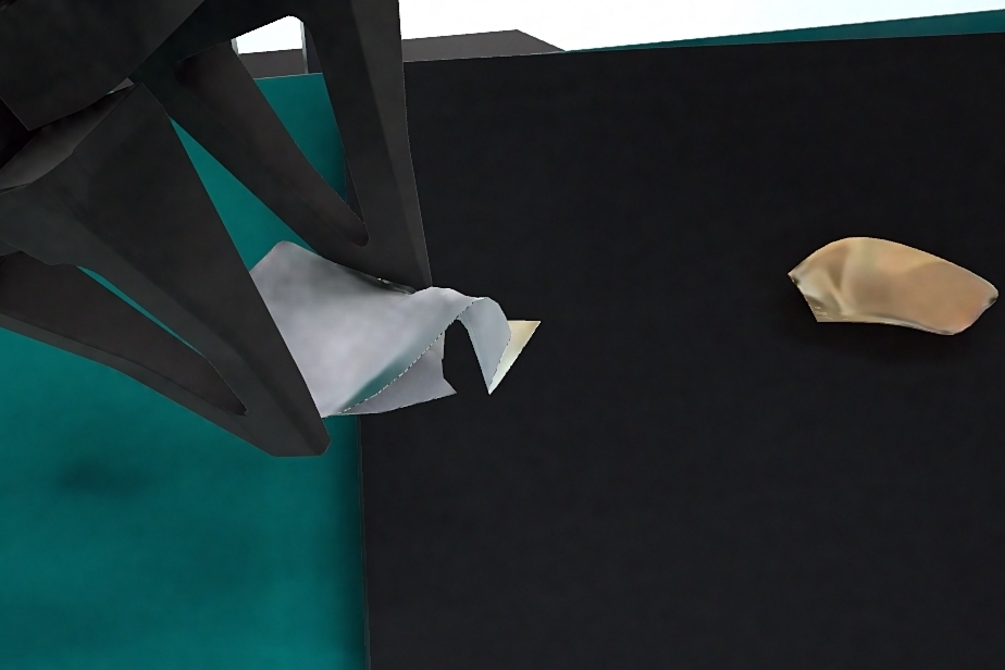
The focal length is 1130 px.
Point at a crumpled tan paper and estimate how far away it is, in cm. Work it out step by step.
Position in the image: (914, 292)
Edge pixels: (788, 273), (998, 295)
Size in pixels = √((998 - 788)² + (295 - 273)²) = 211 px
True size ≈ 4.8 cm
Depth = focal length · true size / size in pixels = 1130 · 4.8 / 211 = 25.7 cm
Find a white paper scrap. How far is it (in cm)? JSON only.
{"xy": [363, 355], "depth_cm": 20.5}
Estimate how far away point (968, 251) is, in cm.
28.6
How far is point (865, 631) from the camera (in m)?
0.22
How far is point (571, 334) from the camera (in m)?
0.27
